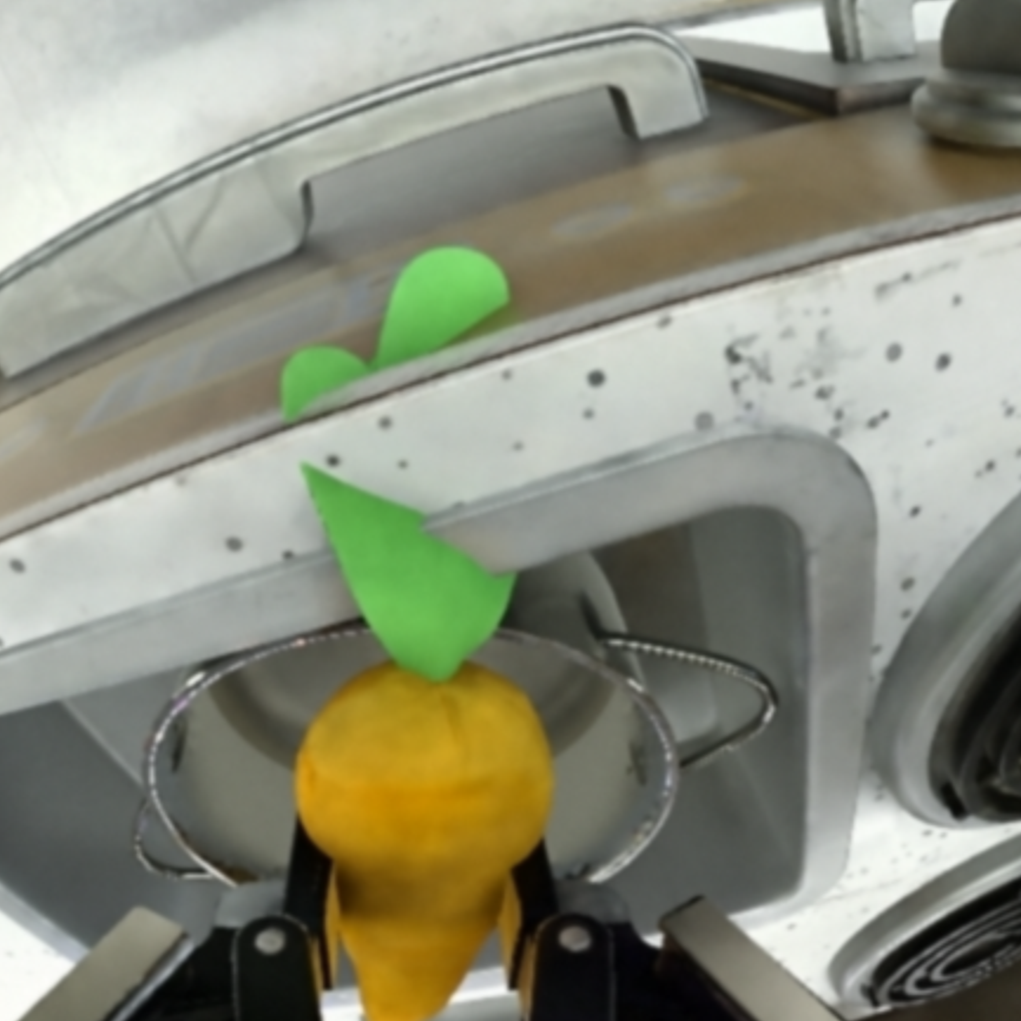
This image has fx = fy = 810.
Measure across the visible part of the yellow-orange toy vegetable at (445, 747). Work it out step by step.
Actual span ≈ 4.1 cm
Endpoints: (302, 745), (549, 749)
Span in the image = √((549 − 302)² + (749 − 745)²) = 247 px
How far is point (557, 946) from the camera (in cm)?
10.8
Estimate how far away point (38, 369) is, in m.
0.25
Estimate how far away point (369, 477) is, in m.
0.12
